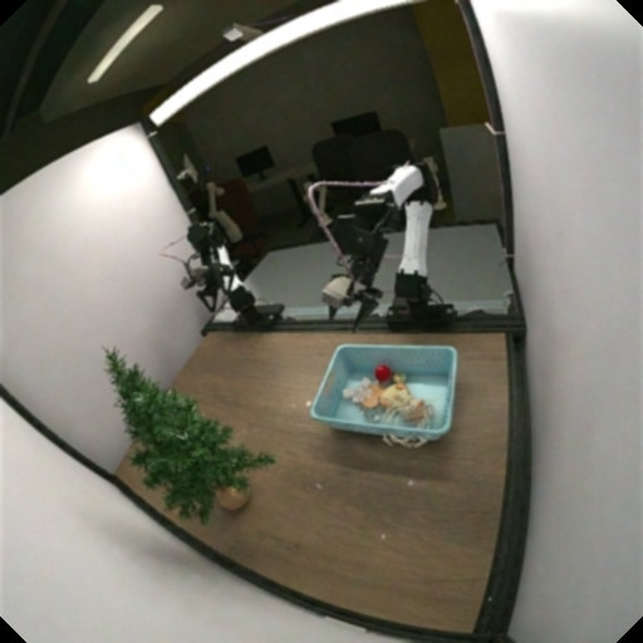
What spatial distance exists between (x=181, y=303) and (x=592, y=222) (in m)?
1.306

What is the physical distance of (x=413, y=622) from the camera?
310 millimetres

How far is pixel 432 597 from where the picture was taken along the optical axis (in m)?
0.336

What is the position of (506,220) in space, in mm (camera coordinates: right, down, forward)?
(568, -310, 764)

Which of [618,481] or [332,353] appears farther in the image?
[332,353]

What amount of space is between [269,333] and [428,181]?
2.372 feet

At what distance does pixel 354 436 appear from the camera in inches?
25.71

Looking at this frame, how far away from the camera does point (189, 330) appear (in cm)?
121.0

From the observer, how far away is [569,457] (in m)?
0.285

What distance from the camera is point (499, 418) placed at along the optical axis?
21.54 inches

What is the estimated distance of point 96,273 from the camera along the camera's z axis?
830 mm

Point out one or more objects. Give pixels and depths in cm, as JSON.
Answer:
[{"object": "light blue plastic basket", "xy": [340, 408], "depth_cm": 72.2}]

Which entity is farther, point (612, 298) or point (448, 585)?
point (448, 585)

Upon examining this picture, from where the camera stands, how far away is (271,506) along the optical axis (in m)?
0.577

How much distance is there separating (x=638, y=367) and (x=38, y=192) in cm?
134.3

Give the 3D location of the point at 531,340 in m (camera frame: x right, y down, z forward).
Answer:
(0.517, 0.048, 0.613)

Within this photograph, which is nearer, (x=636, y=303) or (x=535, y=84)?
(x=636, y=303)

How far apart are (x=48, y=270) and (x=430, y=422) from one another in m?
1.176
